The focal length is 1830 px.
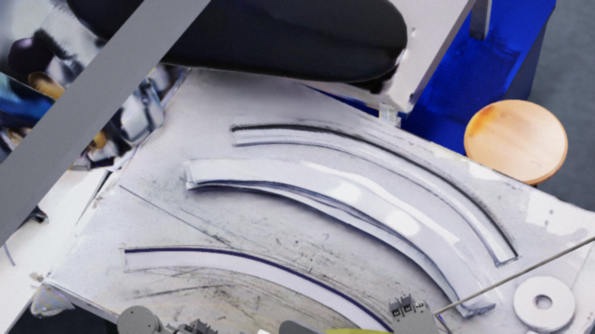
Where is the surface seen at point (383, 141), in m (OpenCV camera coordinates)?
(0.221, -0.064, 4.682)

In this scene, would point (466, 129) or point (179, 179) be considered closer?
point (179, 179)

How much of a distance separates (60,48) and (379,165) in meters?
0.888

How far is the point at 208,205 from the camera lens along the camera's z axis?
4584 millimetres

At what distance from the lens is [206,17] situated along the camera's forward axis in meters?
4.616

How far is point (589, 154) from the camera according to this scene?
559.2cm

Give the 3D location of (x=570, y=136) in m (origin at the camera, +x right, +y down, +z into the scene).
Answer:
(0.840, -0.094, 5.629)

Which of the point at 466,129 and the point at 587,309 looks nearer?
the point at 587,309

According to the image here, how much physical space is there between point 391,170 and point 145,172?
0.624 metres

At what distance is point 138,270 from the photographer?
448.3cm

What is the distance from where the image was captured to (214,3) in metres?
4.639

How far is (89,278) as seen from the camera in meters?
4.473

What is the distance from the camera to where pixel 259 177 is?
4.575 metres

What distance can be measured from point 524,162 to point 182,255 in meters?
1.001

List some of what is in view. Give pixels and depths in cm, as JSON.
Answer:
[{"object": "curved white fabric panel", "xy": [407, 221], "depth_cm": 449.8}]

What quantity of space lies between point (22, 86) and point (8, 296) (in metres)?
0.558

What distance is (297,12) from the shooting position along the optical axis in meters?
4.629
